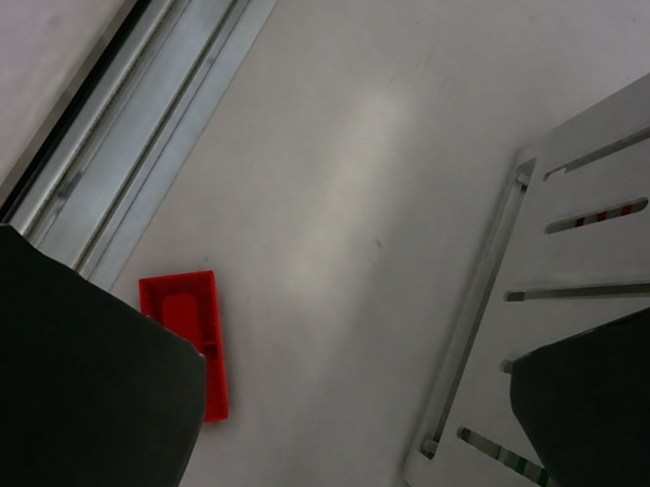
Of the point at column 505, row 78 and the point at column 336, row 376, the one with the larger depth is the point at column 505, row 78.
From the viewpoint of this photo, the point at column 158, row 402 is 0.067 m away.
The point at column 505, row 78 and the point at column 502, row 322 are 0.154 m apart.
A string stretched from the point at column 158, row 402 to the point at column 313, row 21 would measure 0.240 m.
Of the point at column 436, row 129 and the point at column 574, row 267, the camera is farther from the point at column 436, row 129.
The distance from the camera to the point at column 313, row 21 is 0.253 m.
